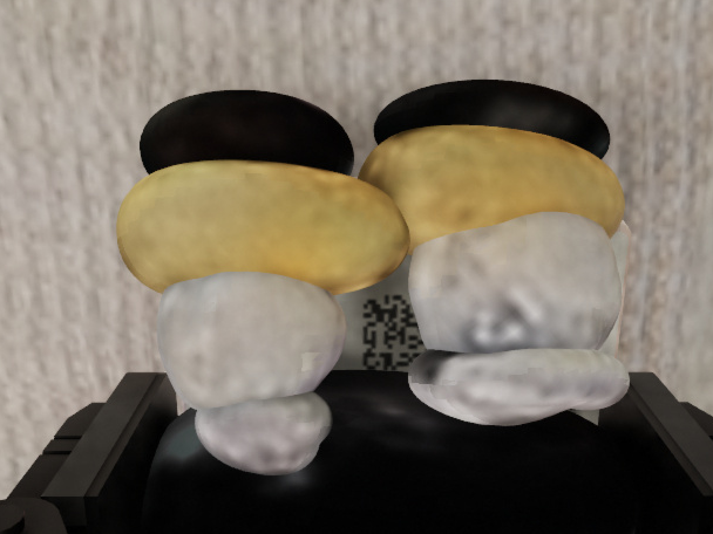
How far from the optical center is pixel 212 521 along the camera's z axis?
0.318ft

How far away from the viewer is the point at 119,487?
0.10m

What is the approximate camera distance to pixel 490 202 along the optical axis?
97 mm

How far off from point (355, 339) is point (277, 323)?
5.4cm

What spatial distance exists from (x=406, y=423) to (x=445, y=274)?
2.4 cm

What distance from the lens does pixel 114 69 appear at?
0.600ft

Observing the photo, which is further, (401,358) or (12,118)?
(12,118)

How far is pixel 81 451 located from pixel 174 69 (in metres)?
0.11

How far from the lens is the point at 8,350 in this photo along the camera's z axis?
8.05 inches

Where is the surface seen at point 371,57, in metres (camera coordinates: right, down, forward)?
(0.004, -0.051, 0.182)

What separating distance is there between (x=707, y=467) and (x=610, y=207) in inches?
1.41

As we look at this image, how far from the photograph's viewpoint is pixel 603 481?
0.10m

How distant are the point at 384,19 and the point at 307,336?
4.33 inches

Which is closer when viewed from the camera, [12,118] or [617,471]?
[617,471]

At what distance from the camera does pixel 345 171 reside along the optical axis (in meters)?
0.11

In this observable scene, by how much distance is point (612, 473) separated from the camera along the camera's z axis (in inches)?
4.22

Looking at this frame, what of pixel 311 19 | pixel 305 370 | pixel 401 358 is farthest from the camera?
pixel 311 19

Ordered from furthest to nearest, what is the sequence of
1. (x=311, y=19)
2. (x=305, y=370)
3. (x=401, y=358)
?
1. (x=311, y=19)
2. (x=401, y=358)
3. (x=305, y=370)

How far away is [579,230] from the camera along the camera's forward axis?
3.83 inches

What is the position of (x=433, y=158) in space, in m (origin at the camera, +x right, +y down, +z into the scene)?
(0.010, -0.015, 0.099)

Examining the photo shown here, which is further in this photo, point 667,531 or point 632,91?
point 632,91

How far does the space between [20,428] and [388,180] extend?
0.524ft

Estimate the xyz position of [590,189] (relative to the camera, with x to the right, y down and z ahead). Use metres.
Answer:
(0.032, -0.011, 0.100)
